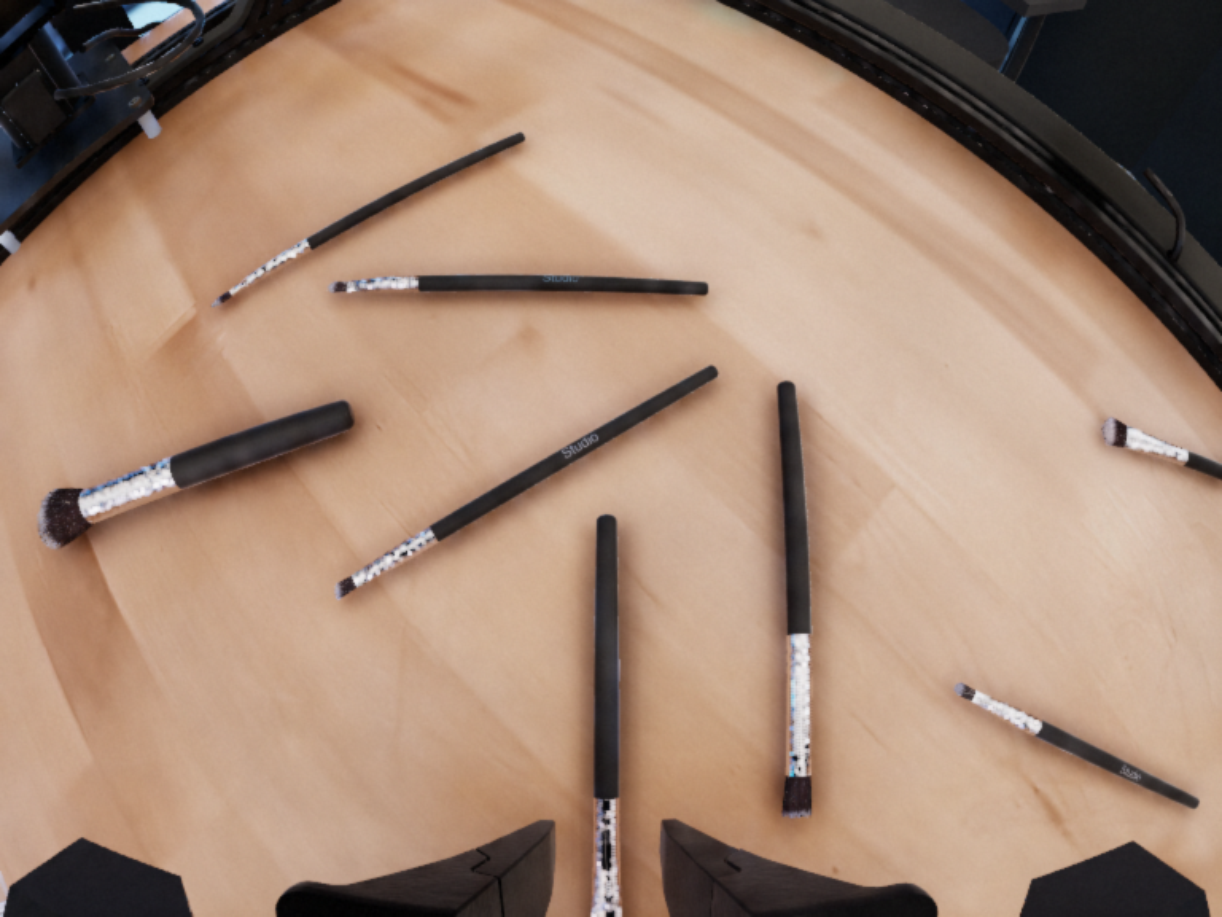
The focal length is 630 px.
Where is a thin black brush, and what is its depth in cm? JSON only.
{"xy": [691, 386], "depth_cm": 20.3}
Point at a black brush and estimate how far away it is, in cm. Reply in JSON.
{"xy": [610, 688], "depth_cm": 16.7}
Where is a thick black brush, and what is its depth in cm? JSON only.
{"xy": [163, 476], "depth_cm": 18.2}
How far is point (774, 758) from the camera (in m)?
0.166
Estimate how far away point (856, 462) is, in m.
0.198
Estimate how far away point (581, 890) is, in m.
0.152
